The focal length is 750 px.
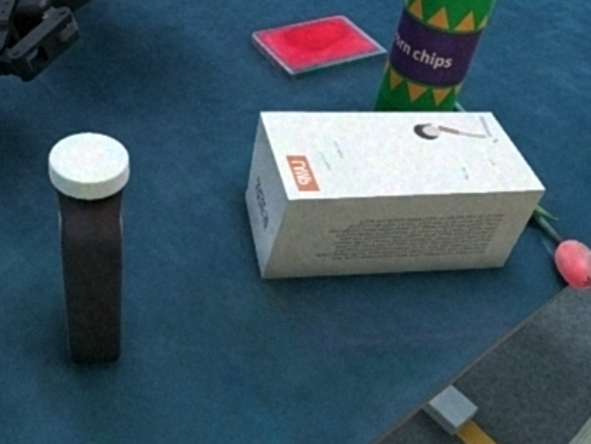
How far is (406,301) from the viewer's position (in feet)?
1.979

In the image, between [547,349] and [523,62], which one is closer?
[523,62]

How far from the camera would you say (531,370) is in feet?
5.095

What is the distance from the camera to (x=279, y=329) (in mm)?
561

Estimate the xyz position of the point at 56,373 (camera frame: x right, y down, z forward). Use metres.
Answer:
(-0.162, 0.103, 0.500)

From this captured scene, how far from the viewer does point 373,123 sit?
2.016 ft

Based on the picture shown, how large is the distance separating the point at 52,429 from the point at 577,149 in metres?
0.588

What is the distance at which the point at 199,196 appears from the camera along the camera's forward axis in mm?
650

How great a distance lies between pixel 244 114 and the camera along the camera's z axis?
0.745 meters

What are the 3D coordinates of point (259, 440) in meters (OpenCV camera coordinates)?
(-0.024, 0.144, 0.492)

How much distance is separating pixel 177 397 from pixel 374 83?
449 millimetres

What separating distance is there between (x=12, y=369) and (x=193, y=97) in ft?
1.151

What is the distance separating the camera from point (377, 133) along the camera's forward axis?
1.987ft

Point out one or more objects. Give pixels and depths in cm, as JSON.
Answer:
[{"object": "red flat case", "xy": [341, 52], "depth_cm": 84.2}, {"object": "green chips can", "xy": [427, 73], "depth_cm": 65.9}, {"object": "dark brown bottle", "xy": [84, 219], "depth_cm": 42.0}, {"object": "white box", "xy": [321, 226], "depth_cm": 56.1}]

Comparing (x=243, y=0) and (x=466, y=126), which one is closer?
(x=466, y=126)

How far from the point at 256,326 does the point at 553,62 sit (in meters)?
0.559

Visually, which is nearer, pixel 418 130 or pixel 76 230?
pixel 76 230

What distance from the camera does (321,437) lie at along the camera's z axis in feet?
1.647
